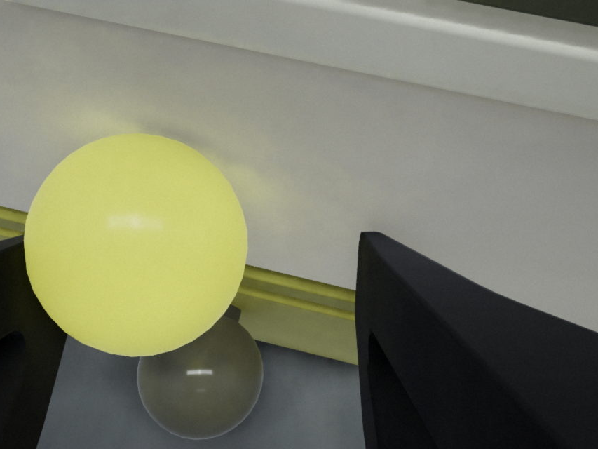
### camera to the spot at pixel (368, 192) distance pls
About 7.4 cm from the camera.

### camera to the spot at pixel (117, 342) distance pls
About 6.6 cm from the camera.

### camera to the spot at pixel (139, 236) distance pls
About 6.2 cm from the camera.

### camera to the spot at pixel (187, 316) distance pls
About 6.6 cm from the camera.

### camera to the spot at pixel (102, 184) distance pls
About 6.3 cm from the camera.

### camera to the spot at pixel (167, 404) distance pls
About 11.9 cm from the camera.

